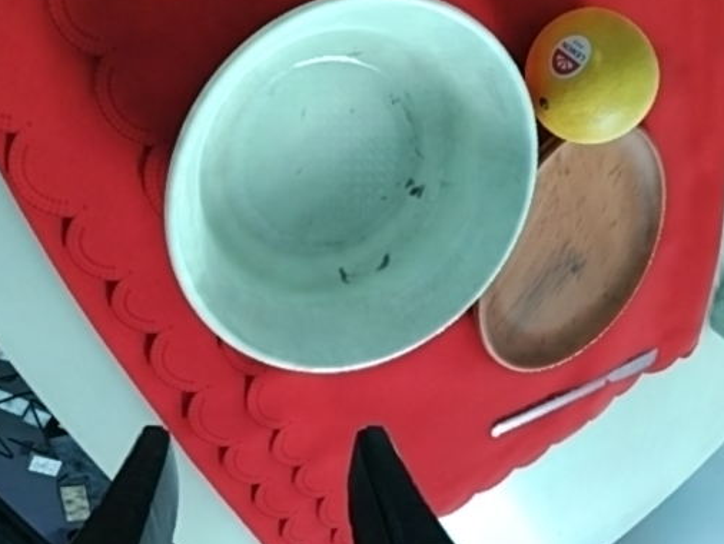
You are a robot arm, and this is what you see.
**Question:** How far into the scene is the surface at <308, 364>, counting from the camera? Report lengths in cm. Round it.
**Answer:** 19

**Question:** Can you tell if the surface at <59, 3> is closer to the camera than the surface at <541, 214>? Yes or no?
**Answer:** Yes

**Question:** Okay, the surface at <521, 59> versus the light green bowl @ <295, 155>: which one's closer to the camera?
**Answer:** light green bowl @ <295, 155>

